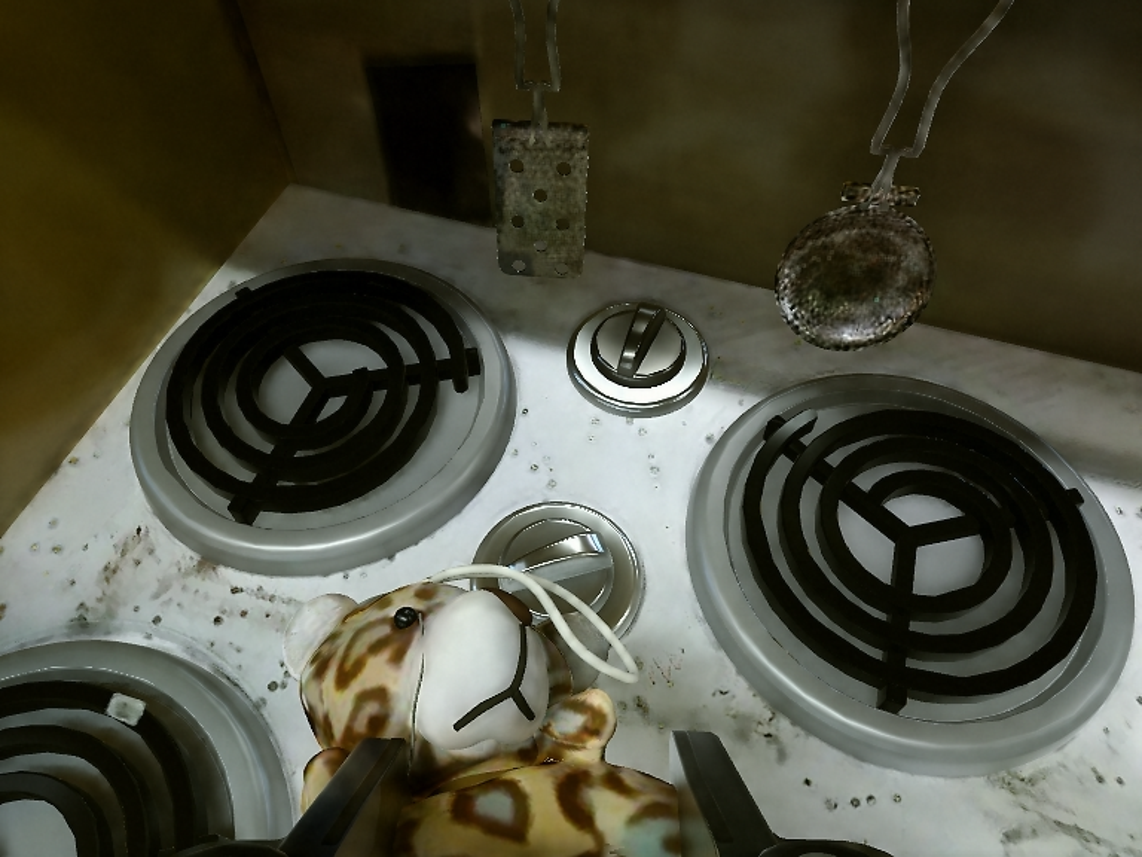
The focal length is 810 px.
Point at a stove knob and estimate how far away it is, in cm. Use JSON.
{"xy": [641, 357], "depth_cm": 28.8}
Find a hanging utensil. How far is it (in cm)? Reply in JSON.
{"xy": [873, 252], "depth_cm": 23.1}
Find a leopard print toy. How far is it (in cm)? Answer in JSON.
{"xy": [524, 784], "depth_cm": 10.3}
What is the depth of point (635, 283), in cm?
32.8
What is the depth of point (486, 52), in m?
0.281
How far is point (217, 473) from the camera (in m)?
0.257
